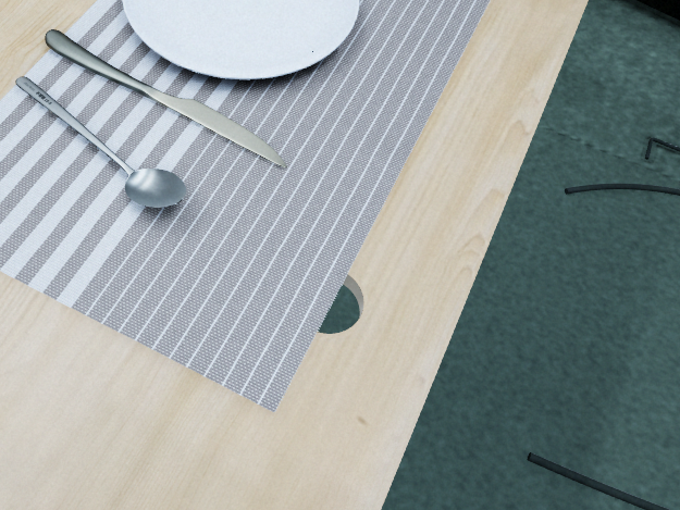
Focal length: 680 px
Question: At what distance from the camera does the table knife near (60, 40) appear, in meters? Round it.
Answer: 0.54

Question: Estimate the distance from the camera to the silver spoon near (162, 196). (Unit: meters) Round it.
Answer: 0.48

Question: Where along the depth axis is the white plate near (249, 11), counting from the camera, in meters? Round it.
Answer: 0.59

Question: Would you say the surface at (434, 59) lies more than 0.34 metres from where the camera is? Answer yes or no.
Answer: Yes

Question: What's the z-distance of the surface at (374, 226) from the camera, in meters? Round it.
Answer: 0.50

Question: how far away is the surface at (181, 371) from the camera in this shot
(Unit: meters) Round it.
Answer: 0.43

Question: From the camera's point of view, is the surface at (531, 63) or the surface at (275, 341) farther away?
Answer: surface at (531, 63)

